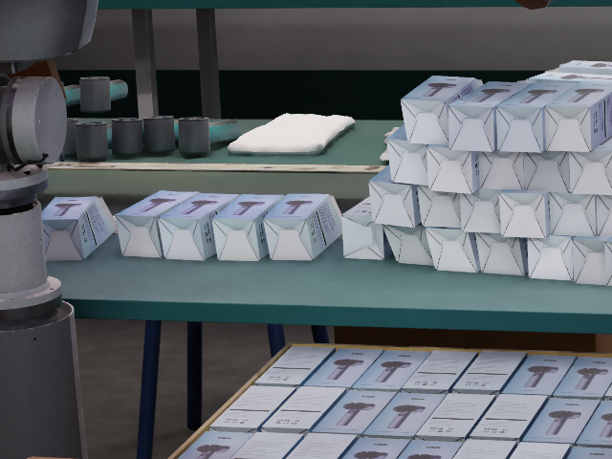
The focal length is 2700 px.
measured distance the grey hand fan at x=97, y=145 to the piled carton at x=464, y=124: 1.05 meters
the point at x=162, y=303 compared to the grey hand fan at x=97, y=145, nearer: the point at x=162, y=303
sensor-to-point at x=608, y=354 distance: 3.31 meters
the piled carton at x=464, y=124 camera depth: 3.40 meters
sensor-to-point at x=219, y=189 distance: 4.09 meters
